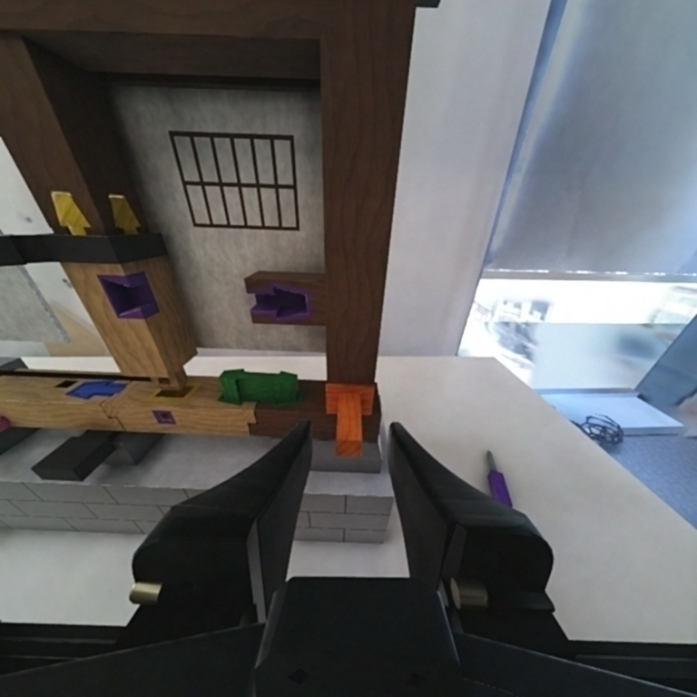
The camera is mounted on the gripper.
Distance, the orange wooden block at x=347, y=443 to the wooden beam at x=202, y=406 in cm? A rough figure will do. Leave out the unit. 11
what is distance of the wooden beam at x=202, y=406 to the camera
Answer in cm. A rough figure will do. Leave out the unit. 16
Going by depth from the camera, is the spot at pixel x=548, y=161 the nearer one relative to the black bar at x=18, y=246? no
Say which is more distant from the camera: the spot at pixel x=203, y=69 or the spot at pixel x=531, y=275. spot at pixel x=531, y=275
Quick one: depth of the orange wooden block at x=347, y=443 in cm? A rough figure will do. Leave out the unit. 11
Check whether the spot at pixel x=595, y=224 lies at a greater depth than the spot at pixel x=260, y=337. yes
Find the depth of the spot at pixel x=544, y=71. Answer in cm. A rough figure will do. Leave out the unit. 53
